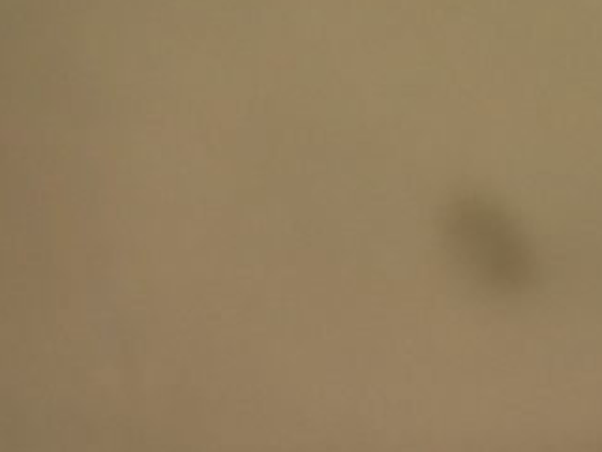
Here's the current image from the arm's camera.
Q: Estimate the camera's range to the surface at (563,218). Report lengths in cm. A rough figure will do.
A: About 10cm.
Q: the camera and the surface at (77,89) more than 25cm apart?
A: No.
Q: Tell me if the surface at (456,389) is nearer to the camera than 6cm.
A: No.
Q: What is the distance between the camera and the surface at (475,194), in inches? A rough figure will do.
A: 4in from the camera.
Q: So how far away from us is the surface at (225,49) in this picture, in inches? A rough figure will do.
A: It's roughly 4in from the lens.
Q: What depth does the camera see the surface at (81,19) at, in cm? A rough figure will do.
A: Maybe 11cm.
